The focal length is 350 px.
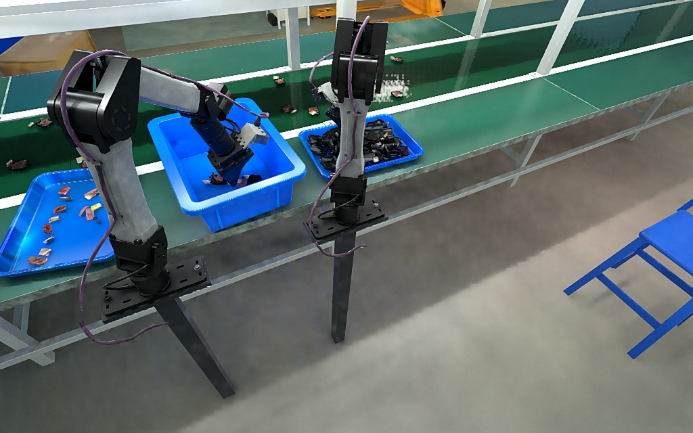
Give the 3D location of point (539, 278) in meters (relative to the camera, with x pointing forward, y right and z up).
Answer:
(1.700, 0.945, -0.304)

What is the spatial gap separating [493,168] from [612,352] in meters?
1.212

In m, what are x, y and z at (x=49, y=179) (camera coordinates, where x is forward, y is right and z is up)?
(0.920, -0.788, 0.098)

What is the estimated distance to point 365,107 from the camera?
653mm

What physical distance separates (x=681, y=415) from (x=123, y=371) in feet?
6.978

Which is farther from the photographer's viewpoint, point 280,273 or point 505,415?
point 280,273

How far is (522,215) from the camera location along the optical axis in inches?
78.20

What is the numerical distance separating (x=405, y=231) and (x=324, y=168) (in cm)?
94.5

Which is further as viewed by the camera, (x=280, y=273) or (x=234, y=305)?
(x=280, y=273)

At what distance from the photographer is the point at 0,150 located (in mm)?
1019

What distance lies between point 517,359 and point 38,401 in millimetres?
1817

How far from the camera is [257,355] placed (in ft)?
4.545

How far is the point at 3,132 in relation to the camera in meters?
1.076

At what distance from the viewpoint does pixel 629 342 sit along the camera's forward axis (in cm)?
149.8

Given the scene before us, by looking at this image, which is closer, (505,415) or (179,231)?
(179,231)

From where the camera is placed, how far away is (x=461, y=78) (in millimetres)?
1475

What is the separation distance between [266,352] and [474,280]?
3.311 ft

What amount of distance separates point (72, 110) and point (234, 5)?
51.5 cm

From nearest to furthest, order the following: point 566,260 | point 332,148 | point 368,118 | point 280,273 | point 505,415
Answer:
point 332,148 → point 368,118 → point 505,415 → point 280,273 → point 566,260

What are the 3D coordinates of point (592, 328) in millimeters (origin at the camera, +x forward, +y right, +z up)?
(1534, 1090, -496)

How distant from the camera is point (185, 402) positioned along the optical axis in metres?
1.261

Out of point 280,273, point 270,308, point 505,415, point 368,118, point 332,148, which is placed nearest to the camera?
point 332,148

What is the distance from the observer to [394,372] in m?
1.367
